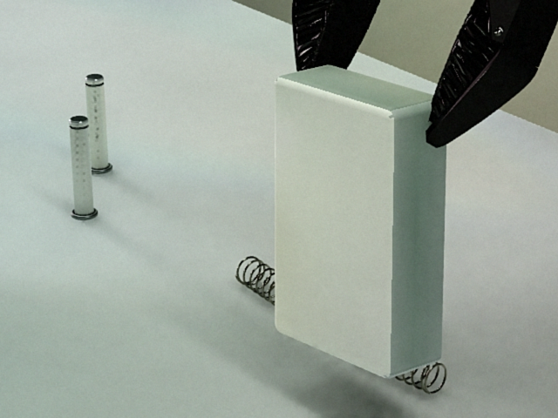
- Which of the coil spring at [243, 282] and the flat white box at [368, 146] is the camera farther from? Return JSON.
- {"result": "coil spring"}
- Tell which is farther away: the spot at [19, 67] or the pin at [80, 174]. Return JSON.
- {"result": "spot at [19, 67]"}
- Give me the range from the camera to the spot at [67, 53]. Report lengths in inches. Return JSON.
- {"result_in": 58.5}
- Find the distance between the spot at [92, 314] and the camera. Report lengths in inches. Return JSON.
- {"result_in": 44.4}
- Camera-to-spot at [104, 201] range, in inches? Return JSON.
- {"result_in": 49.6}
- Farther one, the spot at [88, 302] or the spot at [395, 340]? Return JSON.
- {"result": "spot at [88, 302]"}
